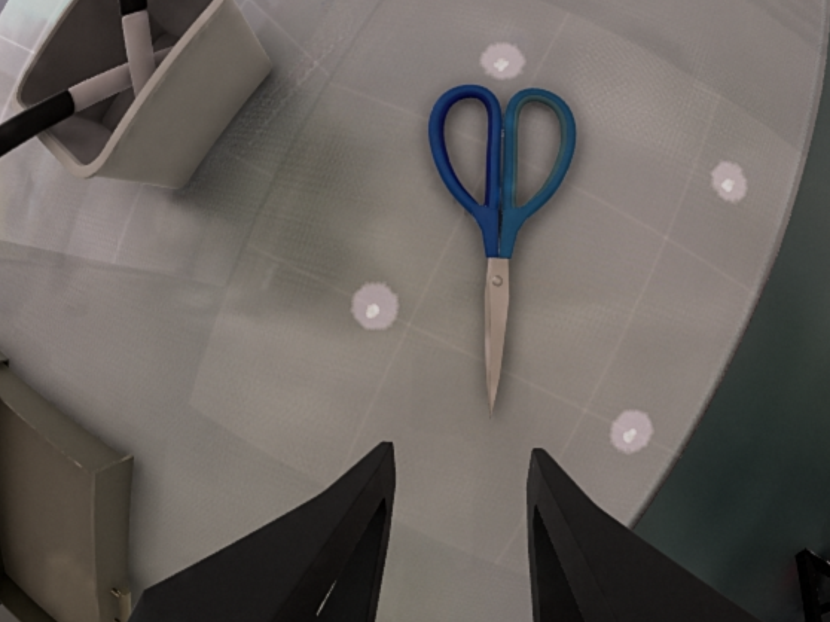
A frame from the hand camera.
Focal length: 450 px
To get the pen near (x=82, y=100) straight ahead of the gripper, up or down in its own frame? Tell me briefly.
The gripper should go up.
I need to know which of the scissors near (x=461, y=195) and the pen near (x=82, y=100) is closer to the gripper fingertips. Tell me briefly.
Nearer: the scissors
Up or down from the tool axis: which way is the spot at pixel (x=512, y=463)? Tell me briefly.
The gripper should go down.
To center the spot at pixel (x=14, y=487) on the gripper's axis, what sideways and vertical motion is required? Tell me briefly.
Shift 0.357 m to the left and 0.125 m down.
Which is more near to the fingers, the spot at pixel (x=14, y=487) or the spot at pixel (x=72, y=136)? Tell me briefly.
Go with the spot at pixel (x=72, y=136).
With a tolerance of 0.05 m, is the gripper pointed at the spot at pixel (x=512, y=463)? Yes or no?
No.
